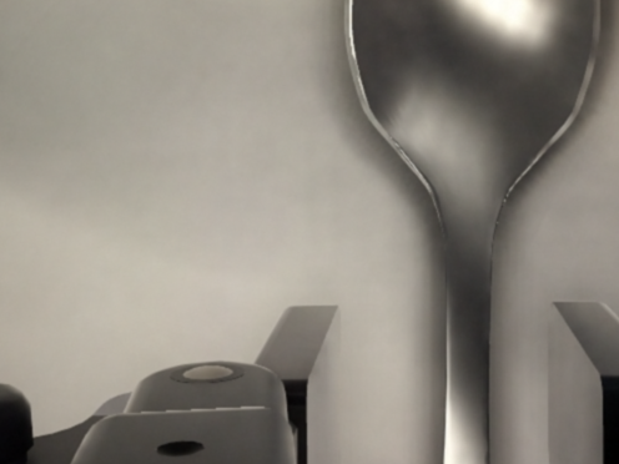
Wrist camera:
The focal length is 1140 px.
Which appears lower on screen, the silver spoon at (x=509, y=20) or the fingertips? the fingertips
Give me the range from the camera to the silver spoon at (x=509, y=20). 172mm
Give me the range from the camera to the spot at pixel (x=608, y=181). 173mm
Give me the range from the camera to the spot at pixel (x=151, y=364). 171mm
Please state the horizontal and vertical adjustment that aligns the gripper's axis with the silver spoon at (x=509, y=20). right: 11mm / up: 47mm
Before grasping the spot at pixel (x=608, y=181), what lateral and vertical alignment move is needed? right: 26mm / up: 22mm
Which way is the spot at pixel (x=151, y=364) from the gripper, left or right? left
